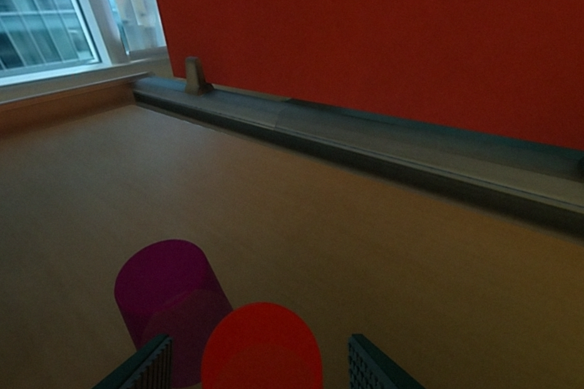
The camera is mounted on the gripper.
sideways offset the surface at x=94, y=283 vs gripper

It comes to 165 mm to the left.

In the gripper's own coordinates, how far up or down is the surface at x=94, y=283 from its approach axis?

7 mm up in the wrist view.

Whether the surface at x=213, y=258 is to the gripper's right.

no

How far does the arm still need to advance before the fingertips are even with the surface at x=213, y=258?

About 145 mm, forward only.

In the wrist camera image, what side-to-side and up-down translation aligns the tool tip with the surface at x=543, y=184?

327 mm to the right and 113 mm up.

Is the gripper going to be short of the surface at x=94, y=283 even after moving 200 mm in the direction it points?

no

